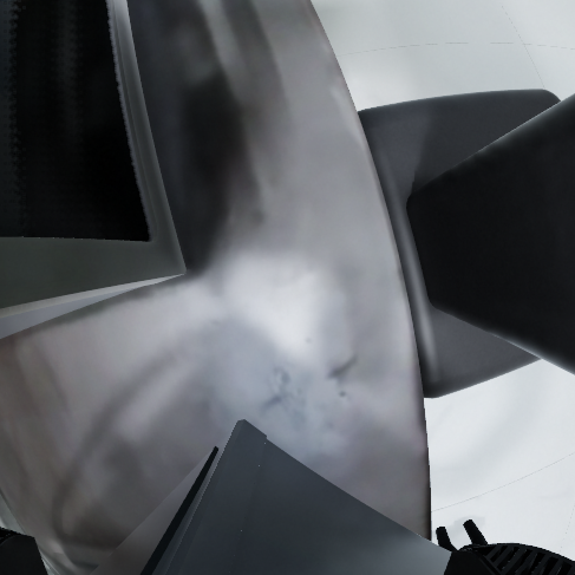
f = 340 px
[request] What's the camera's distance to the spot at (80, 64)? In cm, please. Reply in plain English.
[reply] From where the picture was taken, the spot at (80, 64) is about 12.8 centimeters away.
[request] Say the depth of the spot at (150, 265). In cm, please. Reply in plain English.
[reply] The depth of the spot at (150, 265) is 16.2 centimeters.
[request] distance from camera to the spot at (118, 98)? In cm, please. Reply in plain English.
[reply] The z-distance from the camera to the spot at (118, 98) is 16.7 centimeters.
